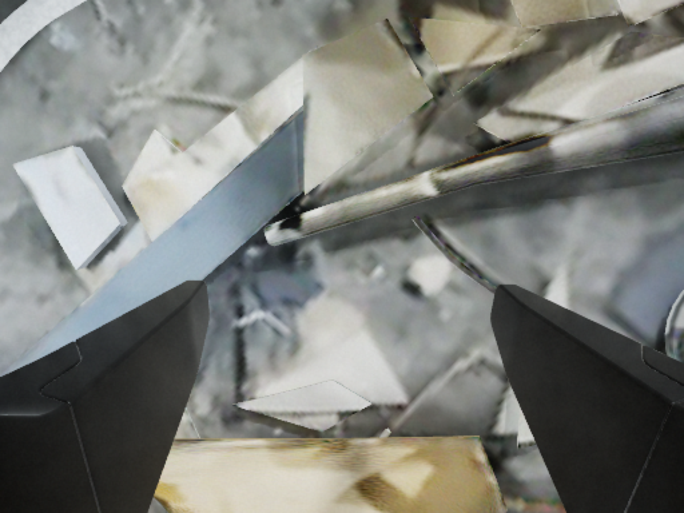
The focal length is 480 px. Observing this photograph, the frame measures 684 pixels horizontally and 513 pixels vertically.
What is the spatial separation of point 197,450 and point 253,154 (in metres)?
0.100

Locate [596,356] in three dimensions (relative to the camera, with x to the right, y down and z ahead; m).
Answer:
(0.040, 0.016, 0.076)

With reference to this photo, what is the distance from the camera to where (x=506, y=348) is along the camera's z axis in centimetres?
10.4

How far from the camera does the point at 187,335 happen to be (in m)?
0.094

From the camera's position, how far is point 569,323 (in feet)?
0.286

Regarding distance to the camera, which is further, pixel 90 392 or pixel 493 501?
pixel 493 501

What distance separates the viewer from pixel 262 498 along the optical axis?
0.161m

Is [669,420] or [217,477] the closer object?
[669,420]

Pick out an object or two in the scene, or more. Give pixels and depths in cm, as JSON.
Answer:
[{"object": "long thin rod", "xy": [636, 126], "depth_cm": 14.9}, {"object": "small white slab", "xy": [56, 186], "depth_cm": 16.7}]

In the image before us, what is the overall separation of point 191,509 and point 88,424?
0.116 metres

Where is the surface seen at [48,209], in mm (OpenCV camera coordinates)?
(-103, -17, 168)

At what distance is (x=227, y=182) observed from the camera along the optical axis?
0.544 feet

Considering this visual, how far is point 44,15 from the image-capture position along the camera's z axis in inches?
6.75

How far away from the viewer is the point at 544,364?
90mm

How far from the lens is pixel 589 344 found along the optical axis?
79mm

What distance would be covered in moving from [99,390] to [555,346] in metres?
0.075

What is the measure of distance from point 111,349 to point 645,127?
0.159m

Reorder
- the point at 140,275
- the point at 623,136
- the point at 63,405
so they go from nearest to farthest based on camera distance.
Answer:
1. the point at 63,405
2. the point at 623,136
3. the point at 140,275
